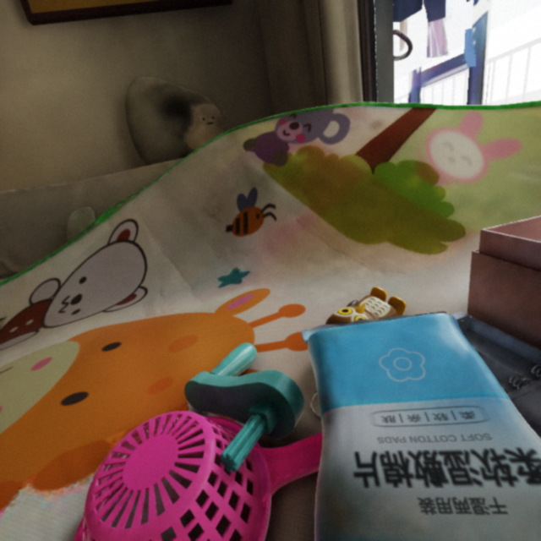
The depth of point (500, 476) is 8 cm.
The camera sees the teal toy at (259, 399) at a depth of 13 cm.
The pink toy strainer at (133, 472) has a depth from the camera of 10 cm.
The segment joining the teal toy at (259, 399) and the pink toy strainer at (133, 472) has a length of 6 cm.
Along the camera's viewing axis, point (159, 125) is 105 cm out.
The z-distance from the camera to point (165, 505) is 9 cm.
